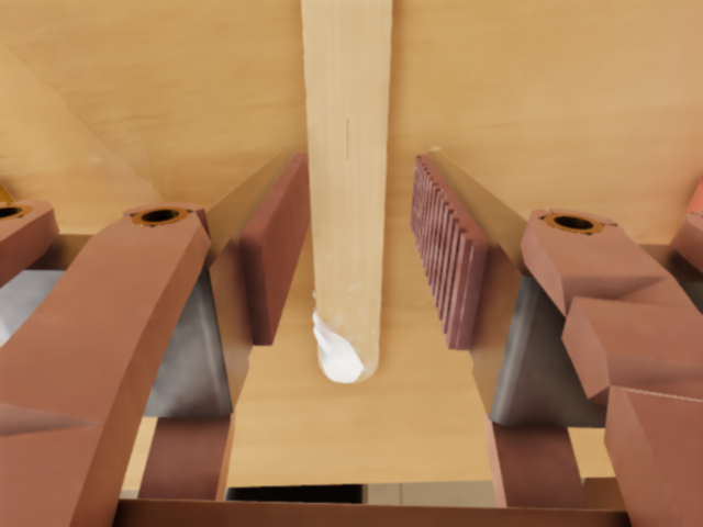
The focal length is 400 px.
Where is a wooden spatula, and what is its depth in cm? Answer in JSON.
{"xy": [338, 74], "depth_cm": 12.1}
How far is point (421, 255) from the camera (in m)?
0.09
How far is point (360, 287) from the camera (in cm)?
15.4
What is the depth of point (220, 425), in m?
0.05
